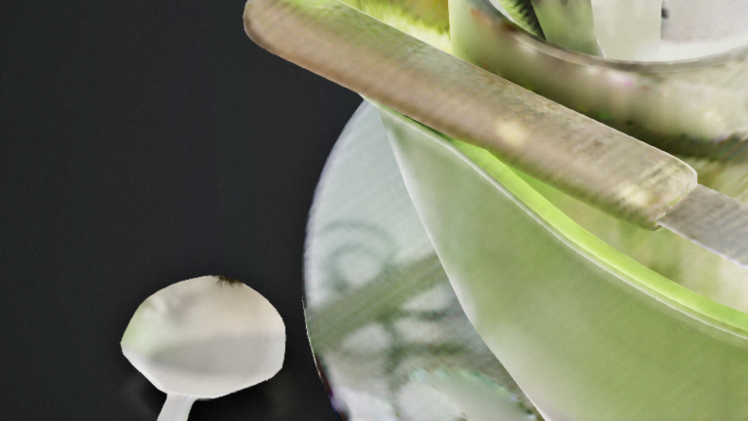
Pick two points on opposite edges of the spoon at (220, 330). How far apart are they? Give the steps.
Actual span ≈ 3.0 cm
Opposite edges: (140, 371), (272, 305)
Span in pixels = √((272 − 140)² + (371 − 305)²) = 148 px
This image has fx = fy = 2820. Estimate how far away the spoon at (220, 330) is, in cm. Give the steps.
Depth = focal length × actual span / span in pixels = 2820 × 3.0 / 148 = 57.2 cm
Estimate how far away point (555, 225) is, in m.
0.467
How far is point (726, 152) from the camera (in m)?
0.504
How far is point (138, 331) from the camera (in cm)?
57.6
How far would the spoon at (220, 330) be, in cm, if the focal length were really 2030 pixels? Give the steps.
Depth = focal length × actual span / span in pixels = 2030 × 3.0 / 148 = 41.1 cm
